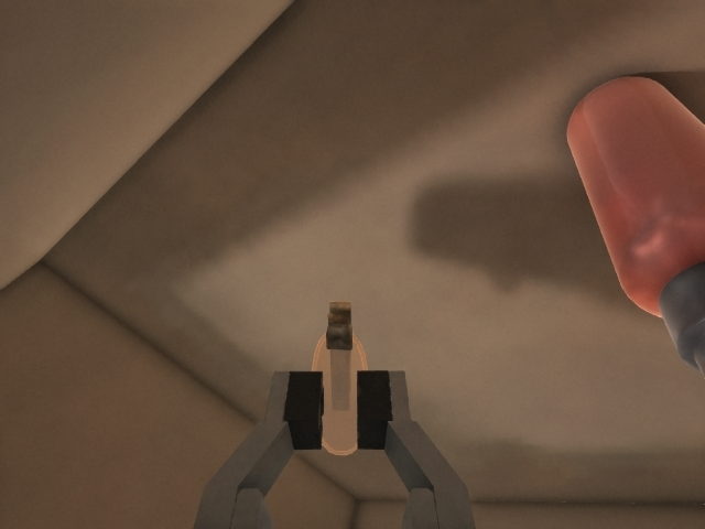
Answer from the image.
Between the spot at 83,148 and the spot at 383,64, the one that lies farther from the camera is the spot at 383,64.
From the viewpoint of this photo, the spot at 19,473 is 9 inches away.
The spot at 77,508 and the spot at 83,148 are 10 inches apart.
